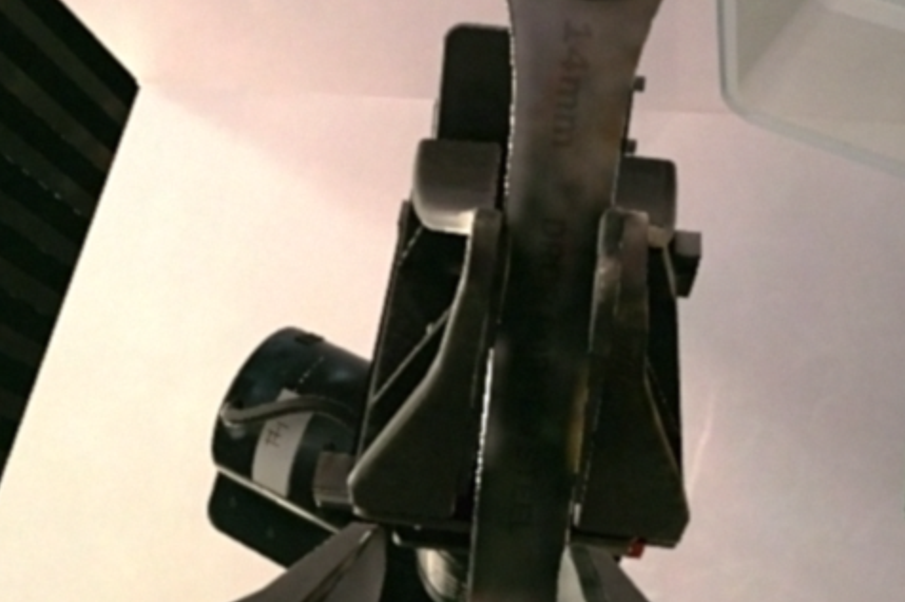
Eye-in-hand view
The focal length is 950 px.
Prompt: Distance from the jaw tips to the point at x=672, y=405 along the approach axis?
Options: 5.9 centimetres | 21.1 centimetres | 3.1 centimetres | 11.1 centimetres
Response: 5.9 centimetres

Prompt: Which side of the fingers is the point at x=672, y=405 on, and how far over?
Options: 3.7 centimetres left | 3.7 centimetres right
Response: 3.7 centimetres right

